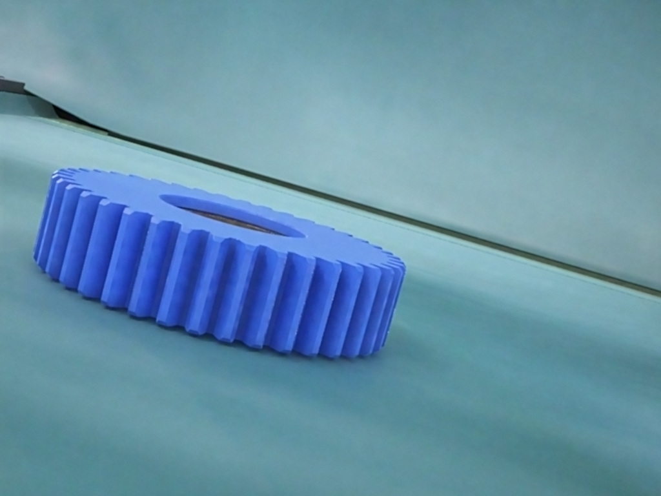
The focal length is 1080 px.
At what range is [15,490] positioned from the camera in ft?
0.398

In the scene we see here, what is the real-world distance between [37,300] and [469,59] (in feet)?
1.498

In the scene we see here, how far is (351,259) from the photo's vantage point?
0.762 ft

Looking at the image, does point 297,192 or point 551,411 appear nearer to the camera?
point 551,411

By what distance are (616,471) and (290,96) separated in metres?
0.467

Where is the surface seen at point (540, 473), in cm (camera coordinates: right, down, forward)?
(3.6, 3.9, 18.7)

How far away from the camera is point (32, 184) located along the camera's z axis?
1.189 ft

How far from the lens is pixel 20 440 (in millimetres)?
136

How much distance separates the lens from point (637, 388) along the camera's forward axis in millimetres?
296

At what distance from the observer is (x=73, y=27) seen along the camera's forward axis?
65.0cm

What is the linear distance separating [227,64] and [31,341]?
486 millimetres

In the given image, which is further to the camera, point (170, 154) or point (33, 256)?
point (170, 154)

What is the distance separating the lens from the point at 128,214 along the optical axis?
215 mm

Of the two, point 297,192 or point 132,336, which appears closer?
point 132,336

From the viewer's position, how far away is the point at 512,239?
612 millimetres

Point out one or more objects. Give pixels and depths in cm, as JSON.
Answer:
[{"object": "large blue gear", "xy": [135, 237], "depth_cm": 21.7}]

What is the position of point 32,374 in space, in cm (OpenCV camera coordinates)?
(-4.5, 1.9, 16.3)
